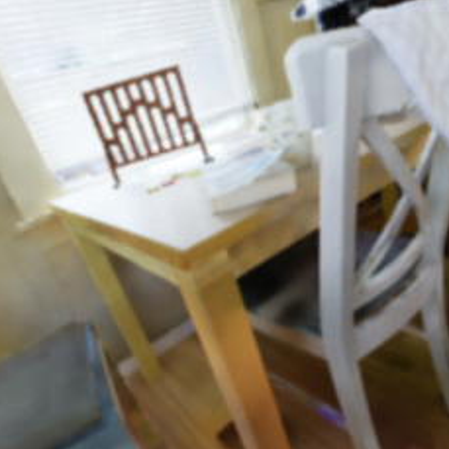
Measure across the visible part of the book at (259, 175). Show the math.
Real size: about 12.4 cm
Edge pixels: (208, 192), (291, 166)
Size in the image = sqrt((291 - 208)^2 + (192 - 166)^2) = 87 px
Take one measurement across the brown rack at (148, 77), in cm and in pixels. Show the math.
Real size: about 26.2 cm
Edge pixels: (100, 139), (191, 110)
Size in the image = sqrt((191 - 100)^2 + (139 - 110)^2) = 96 px
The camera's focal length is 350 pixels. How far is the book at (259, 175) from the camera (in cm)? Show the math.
Distance = focal length * real size / size in the image = 350 * 12.4 / 87 = 49.9 cm
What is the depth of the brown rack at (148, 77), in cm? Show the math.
Distance = focal length * real size / size in the image = 350 * 26.2 / 96 = 95.5 cm
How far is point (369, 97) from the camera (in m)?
0.407
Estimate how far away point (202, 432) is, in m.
1.085
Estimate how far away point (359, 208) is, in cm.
219.1
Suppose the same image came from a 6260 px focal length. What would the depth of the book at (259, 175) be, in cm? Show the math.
Distance = focal length * real size / size in the image = 6260 * 12.4 / 87 = 892.2 cm
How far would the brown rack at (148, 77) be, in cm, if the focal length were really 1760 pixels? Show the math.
Distance = focal length * real size / size in the image = 1760 * 26.2 / 96 = 480.3 cm
